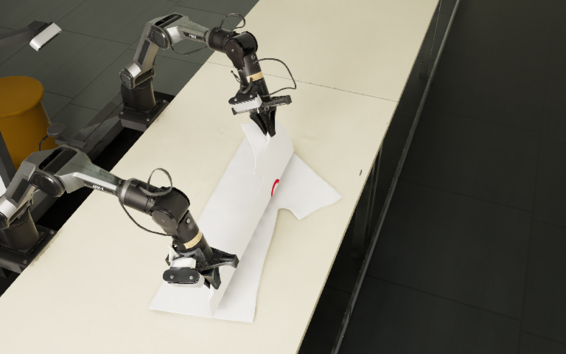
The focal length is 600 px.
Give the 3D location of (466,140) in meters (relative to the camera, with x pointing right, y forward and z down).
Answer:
(0.925, 3.032, -0.184)

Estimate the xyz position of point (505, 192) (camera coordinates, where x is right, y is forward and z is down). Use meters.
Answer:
(1.016, 2.757, 0.072)

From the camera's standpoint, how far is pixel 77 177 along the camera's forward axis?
3.890ft

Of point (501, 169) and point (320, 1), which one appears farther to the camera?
point (501, 169)

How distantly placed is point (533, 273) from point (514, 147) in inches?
31.46

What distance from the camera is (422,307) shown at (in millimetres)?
2296

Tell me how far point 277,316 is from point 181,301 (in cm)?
22.2

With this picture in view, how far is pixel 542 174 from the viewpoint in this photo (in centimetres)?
284.9

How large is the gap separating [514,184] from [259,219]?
168.8 cm

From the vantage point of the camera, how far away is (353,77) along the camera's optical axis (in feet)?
6.888

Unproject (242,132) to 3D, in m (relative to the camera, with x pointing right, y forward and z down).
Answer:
(-0.125, 1.877, -0.139)

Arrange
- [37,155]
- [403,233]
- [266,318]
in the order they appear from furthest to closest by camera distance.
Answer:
[403,233] > [266,318] > [37,155]

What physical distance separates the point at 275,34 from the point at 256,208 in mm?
1022

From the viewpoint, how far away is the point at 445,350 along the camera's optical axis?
7.096ft

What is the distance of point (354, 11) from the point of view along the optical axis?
96.55 inches

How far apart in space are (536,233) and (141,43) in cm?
183.0

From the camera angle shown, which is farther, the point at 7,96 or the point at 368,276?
the point at 7,96

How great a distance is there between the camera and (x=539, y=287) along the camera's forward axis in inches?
93.17

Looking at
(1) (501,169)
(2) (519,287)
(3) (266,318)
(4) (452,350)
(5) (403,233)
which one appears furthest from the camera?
(1) (501,169)

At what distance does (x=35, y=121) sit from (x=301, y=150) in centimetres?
139.4

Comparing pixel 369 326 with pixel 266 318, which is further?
pixel 369 326

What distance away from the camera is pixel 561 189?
2772 mm

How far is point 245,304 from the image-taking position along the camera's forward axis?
1402mm
